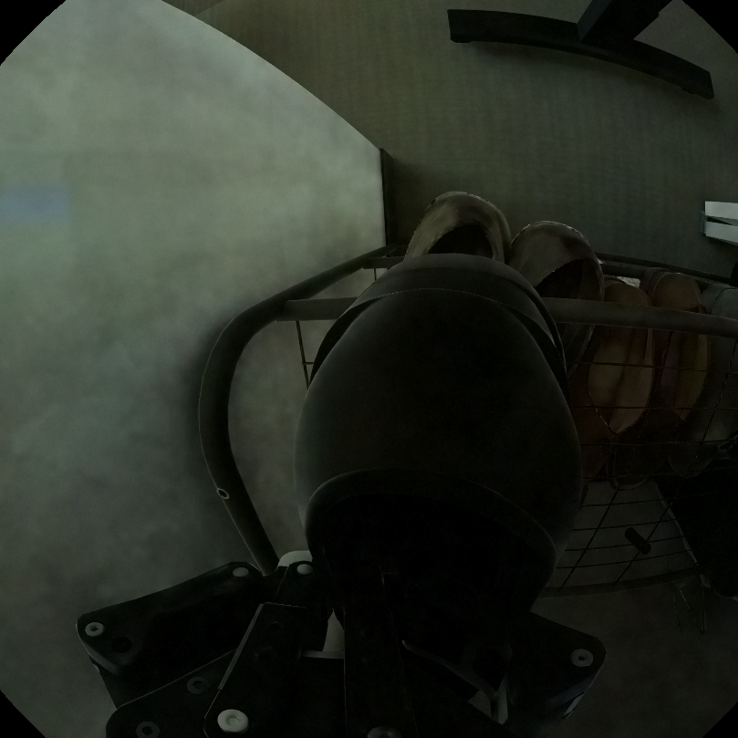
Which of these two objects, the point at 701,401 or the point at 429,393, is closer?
the point at 429,393

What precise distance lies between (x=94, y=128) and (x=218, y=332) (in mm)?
115

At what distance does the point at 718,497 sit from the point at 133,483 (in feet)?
2.54

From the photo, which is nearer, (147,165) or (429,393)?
(429,393)

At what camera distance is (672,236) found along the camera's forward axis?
47.2 centimetres

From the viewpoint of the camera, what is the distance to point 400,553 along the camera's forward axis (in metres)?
0.16

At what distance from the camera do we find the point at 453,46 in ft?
1.42

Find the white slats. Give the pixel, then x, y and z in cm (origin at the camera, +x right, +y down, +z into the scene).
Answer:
[727,236], at (71.6, -27.4, 35.5)

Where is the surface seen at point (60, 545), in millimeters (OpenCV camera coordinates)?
(-102, 57, 66)

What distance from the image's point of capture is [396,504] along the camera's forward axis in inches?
5.48

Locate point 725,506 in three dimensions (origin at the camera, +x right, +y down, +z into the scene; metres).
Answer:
(0.622, 0.235, 0.307)

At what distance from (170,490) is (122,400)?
0.05m

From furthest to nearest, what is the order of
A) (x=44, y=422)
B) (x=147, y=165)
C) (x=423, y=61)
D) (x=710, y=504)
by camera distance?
(x=423, y=61) > (x=710, y=504) > (x=147, y=165) > (x=44, y=422)

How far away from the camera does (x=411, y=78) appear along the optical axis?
1.600 ft

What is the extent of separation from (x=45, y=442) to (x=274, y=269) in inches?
6.74

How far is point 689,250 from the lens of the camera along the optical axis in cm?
46.7

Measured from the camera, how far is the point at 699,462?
0.943 feet

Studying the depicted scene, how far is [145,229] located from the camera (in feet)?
0.34

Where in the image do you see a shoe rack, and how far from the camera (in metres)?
[246, 515], 0.149 metres
